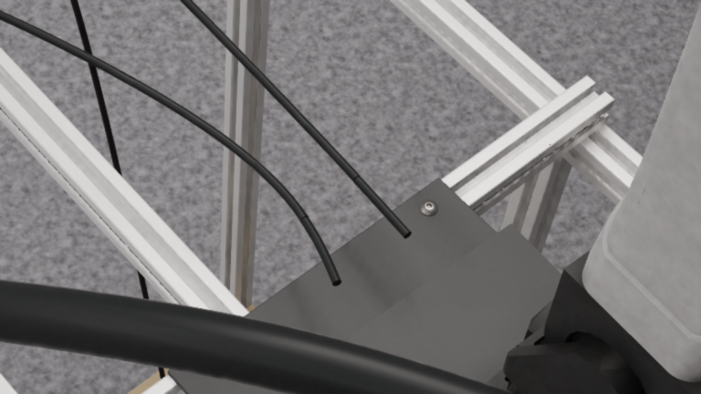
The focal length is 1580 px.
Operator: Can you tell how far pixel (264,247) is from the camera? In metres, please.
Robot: That's 1.47 m.
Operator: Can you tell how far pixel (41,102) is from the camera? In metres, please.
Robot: That's 0.78 m.
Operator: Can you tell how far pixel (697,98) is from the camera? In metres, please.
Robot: That's 0.44 m.
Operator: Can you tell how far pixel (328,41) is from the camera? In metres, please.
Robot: That's 1.62 m.
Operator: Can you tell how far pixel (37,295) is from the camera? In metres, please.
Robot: That's 0.29 m.
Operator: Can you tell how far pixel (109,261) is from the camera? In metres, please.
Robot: That's 1.45 m.
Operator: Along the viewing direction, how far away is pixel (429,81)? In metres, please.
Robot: About 1.60 m from the camera.
